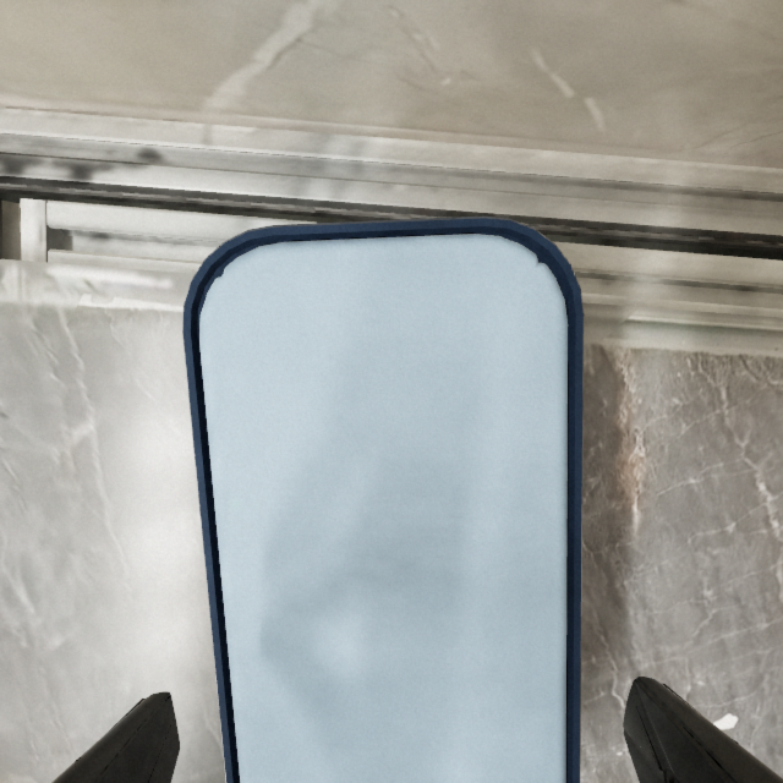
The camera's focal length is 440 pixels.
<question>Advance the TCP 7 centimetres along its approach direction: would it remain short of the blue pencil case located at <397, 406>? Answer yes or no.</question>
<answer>No</answer>
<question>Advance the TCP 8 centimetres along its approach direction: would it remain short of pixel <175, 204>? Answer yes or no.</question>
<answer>Yes</answer>
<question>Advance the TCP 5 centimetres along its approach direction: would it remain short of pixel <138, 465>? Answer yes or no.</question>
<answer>Yes</answer>
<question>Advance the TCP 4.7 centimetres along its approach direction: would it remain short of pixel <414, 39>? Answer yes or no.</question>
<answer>Yes</answer>
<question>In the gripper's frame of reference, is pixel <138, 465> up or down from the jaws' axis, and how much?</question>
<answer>Up by 1.1 centimetres</answer>
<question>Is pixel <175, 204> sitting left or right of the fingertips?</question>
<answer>Left</answer>
